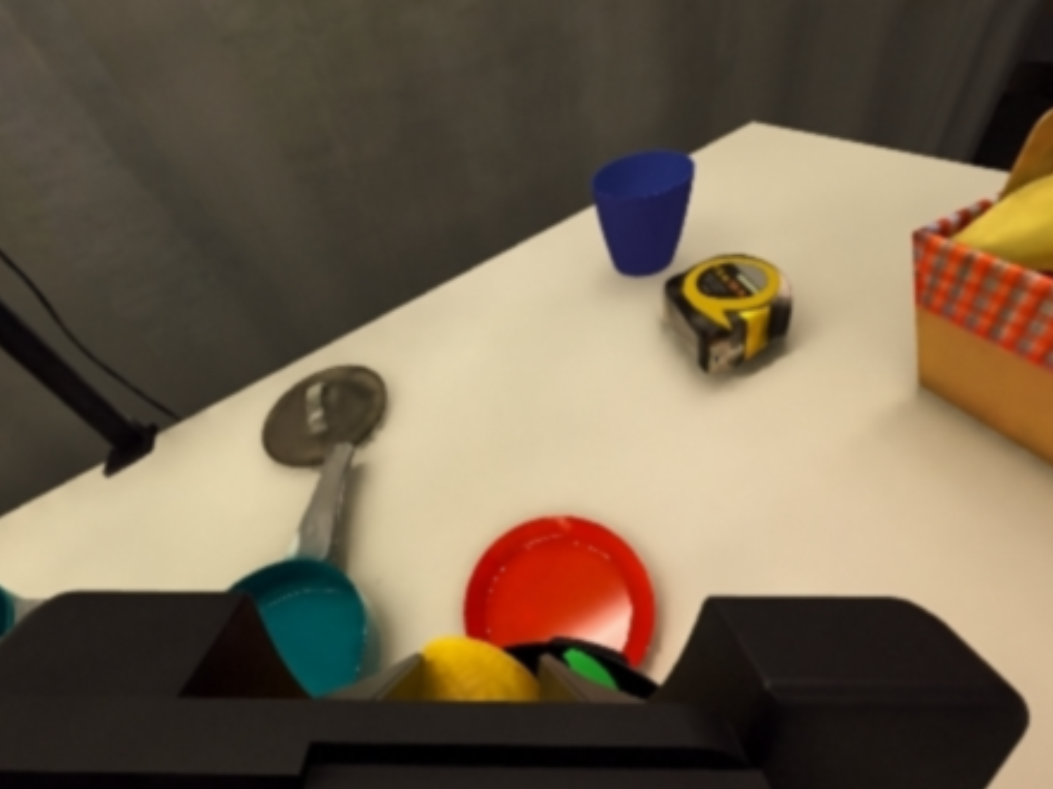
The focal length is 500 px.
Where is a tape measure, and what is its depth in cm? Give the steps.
Position in the image: (728, 288)
Edge pixels: (702, 261), (757, 351)
Apparent size = sqrt((757 - 702)^2 + (351 - 261)^2) = 105 px
Physical size ≈ 7.5 cm
Distance from the camera = focal length * physical size / apparent size = 500 * 7.5 / 105 = 35.7 cm
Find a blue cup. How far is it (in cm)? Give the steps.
Position in the image: (647, 234)
Edge pixels: (642, 152), (642, 275)
Apparent size = 275 - 152 = 123 px
Physical size ≈ 10.1 cm
Distance from the camera = focal length * physical size / apparent size = 500 * 10.1 / 123 = 41.1 cm
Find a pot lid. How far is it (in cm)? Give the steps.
Position in the image: (300, 426)
Edge pixels: (263, 446), (384, 386)
Apparent size = sqrt((384 - 263)^2 + (446 - 386)^2) = 135 px
Physical size ≈ 10.9 cm
Distance from the camera = focal length * physical size / apparent size = 500 * 10.9 / 135 = 40.4 cm
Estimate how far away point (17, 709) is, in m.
0.035
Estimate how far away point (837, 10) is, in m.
0.909
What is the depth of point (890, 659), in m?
0.039
